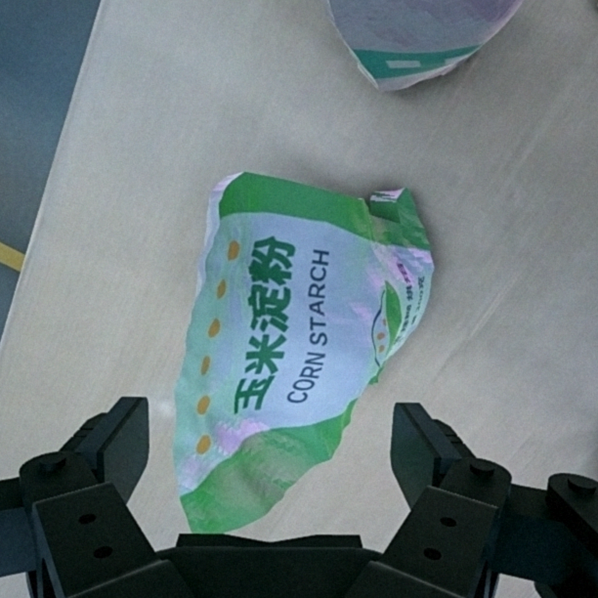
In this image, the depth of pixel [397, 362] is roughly 14.2 inches.
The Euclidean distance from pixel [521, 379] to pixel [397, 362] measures 3.7 inches.
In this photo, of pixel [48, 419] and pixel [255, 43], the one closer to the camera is pixel [255, 43].
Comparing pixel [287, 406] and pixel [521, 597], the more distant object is pixel [521, 597].
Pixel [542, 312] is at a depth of 13.5 inches.
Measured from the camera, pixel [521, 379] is 14.3 inches away.
